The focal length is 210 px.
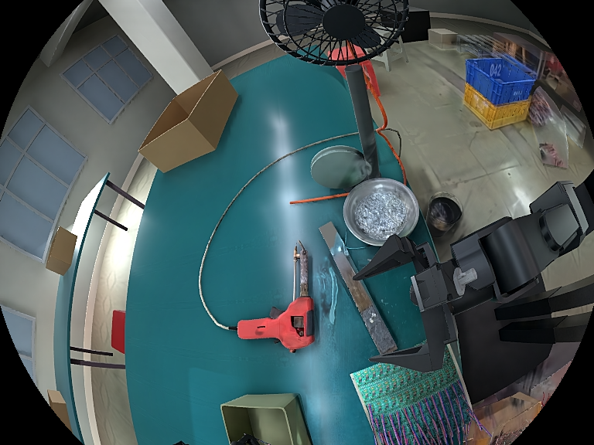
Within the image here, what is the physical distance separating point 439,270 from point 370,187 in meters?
0.302

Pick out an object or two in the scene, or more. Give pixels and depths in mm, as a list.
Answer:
- long rectangular bar [366,304]: 302 mm
- silvery scraps [371,218]: 369 mm

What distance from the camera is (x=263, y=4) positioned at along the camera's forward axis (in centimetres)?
12.7

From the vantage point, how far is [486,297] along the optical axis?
130mm

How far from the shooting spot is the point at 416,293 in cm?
11.6

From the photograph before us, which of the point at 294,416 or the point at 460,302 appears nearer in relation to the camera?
the point at 460,302

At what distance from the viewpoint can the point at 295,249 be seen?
392 mm

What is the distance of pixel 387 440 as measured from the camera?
183mm

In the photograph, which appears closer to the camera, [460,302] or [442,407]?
[460,302]

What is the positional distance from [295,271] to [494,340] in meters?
0.883

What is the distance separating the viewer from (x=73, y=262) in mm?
1017

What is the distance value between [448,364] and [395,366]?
91mm

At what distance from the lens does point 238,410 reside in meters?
0.268

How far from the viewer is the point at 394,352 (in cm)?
19.1

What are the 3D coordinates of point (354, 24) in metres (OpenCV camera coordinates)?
(0.054, -0.185, 0.132)

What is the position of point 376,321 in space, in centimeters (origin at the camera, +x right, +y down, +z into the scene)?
(12.1, 15.2, 28.5)

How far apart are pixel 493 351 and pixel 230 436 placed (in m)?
0.936

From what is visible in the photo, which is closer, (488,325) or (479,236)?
(479,236)
